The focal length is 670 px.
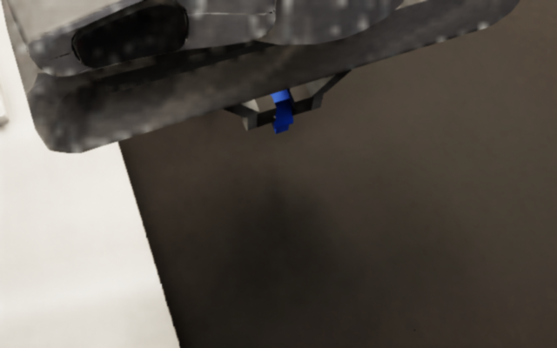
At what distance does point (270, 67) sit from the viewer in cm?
25.2

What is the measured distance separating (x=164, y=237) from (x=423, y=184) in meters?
0.140

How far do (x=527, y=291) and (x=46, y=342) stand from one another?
0.238 metres

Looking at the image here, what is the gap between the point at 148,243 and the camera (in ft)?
1.106

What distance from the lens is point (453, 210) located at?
35.5 centimetres

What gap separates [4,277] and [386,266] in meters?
0.189

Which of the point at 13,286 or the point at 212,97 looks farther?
the point at 13,286

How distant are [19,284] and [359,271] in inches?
6.60

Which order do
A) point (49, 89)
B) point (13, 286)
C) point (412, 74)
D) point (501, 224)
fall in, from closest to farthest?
point (49, 89)
point (13, 286)
point (501, 224)
point (412, 74)

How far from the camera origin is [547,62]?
0.391m

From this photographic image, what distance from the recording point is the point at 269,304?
0.333 m

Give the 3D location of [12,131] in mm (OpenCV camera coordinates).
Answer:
(-141, -22, 354)

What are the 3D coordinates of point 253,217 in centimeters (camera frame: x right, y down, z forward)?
(-1.3, 2.2, 34.9)

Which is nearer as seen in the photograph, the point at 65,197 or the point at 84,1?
the point at 84,1

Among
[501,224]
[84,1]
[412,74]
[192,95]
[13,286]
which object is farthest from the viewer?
[412,74]

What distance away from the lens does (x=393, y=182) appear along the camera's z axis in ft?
1.179

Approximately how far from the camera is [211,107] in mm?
262

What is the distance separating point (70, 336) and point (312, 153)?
15.4 cm

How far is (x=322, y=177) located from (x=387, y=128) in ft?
0.155

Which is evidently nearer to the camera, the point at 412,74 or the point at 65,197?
the point at 65,197

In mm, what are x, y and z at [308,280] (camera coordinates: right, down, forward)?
(15, 54, 338)

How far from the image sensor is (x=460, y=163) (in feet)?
1.197

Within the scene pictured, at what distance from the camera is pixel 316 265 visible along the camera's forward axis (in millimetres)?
341
